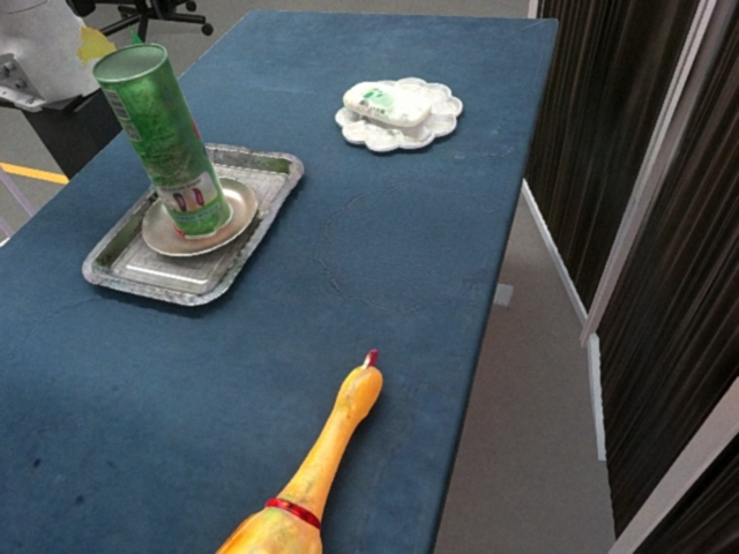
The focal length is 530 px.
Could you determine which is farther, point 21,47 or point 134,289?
point 21,47

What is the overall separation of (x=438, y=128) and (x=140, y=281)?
1.384 ft

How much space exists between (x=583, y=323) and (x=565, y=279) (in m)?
0.12

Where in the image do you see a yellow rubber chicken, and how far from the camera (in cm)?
(282, 530), 35.0 cm

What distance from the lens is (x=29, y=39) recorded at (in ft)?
2.67

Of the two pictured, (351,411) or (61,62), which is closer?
(351,411)

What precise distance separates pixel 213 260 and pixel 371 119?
305 mm

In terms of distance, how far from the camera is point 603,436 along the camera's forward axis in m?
1.11

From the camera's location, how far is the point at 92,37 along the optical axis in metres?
0.62

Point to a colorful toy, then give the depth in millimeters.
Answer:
(91, 46), 632 millimeters

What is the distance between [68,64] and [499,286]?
1.04 metres

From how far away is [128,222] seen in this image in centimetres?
63.7

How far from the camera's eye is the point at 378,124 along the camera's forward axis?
2.411ft

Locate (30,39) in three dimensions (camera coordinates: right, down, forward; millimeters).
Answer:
(-521, -365, 813)

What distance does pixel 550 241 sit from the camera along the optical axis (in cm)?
138.1

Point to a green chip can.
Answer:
[177, 179]

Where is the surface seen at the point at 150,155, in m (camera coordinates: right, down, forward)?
(-0.220, -0.122, 0.531)

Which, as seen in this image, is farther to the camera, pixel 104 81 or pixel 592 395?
pixel 592 395

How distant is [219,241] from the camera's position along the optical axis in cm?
61.3

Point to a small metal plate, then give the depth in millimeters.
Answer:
(159, 230), 637 millimeters

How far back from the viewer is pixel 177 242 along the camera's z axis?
2.035 feet
